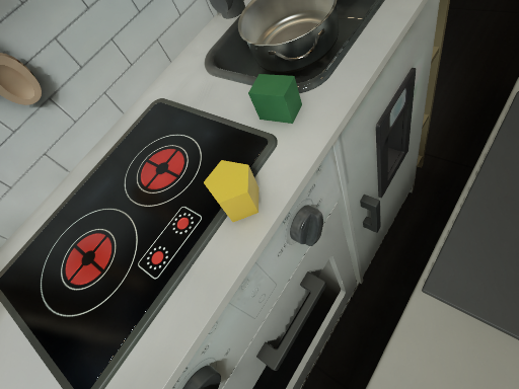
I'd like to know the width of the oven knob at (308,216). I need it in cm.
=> about 3.1 centimetres
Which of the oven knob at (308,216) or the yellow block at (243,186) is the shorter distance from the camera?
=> the yellow block
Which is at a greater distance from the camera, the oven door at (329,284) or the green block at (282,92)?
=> the oven door
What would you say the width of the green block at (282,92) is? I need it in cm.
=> about 5.2 centimetres
